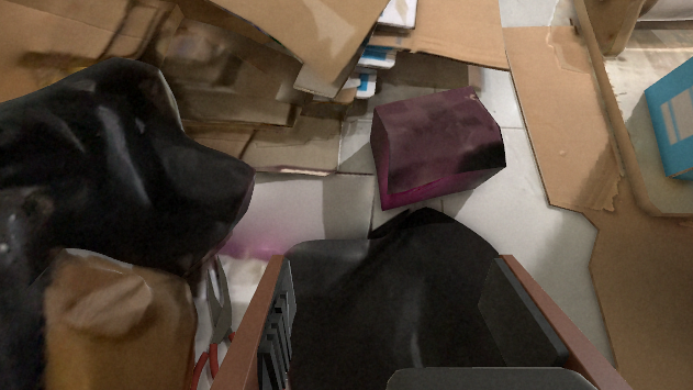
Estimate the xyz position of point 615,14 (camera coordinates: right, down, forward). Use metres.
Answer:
(0.405, -0.271, 0.424)

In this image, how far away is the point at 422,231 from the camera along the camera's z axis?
0.35m

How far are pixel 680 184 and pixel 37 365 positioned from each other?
67.7 cm

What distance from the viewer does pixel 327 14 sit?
0.35 meters

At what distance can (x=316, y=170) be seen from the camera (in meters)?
0.40

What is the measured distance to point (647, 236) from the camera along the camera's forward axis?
0.36 m

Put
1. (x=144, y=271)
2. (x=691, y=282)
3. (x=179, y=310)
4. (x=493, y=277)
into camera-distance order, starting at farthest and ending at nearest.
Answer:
1. (x=691, y=282)
2. (x=179, y=310)
3. (x=144, y=271)
4. (x=493, y=277)

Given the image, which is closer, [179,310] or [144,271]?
[144,271]

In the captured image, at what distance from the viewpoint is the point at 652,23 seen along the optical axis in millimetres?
464

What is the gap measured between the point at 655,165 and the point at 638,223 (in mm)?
84

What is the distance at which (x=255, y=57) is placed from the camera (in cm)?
39.1

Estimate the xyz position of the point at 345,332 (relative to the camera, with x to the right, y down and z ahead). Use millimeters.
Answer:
(-2, 152, 311)

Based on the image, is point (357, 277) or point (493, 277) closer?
point (493, 277)

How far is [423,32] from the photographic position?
1.307 feet

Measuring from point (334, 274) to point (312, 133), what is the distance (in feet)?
0.67

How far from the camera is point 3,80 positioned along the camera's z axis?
33.2cm

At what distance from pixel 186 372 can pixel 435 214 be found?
0.34m
